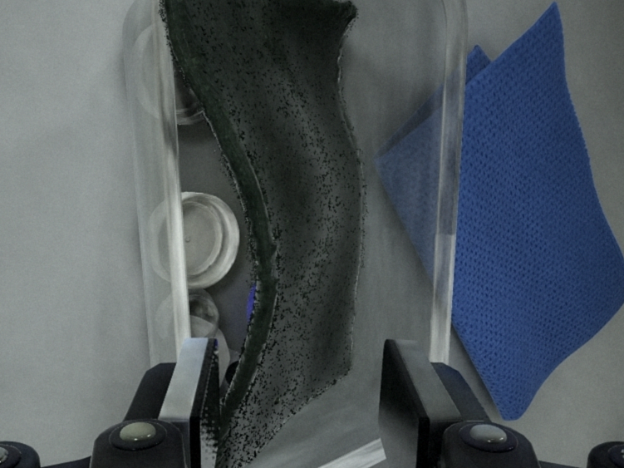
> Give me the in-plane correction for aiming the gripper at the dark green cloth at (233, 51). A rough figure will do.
0.02 meters to the left, then 0.07 meters up
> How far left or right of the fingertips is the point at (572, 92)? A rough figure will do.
0.16 meters to the right
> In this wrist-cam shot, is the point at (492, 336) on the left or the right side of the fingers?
right
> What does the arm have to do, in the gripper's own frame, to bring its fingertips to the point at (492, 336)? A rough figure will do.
0.11 meters to the right, then 0.06 meters down, then 0.19 meters forward
